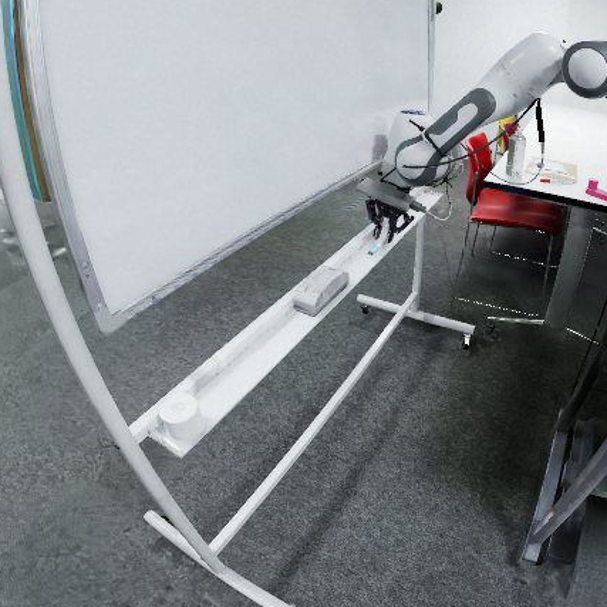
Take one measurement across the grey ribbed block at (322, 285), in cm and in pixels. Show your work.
Actual span ≈ 12.9 cm
Endpoints: (297, 311), (338, 270)
Apparent span = √((338 − 297)² + (311 − 270)²) = 58 px
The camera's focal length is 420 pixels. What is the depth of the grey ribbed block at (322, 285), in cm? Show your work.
Distance from the camera = focal length × actual span / apparent span = 420 × 12.9 / 58 = 93.4 cm
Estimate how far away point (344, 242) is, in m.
2.60
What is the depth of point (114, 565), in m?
0.81
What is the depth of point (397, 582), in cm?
85.4
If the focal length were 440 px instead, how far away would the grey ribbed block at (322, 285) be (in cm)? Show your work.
Distance from the camera = focal length × actual span / apparent span = 440 × 12.9 / 58 = 97.9 cm
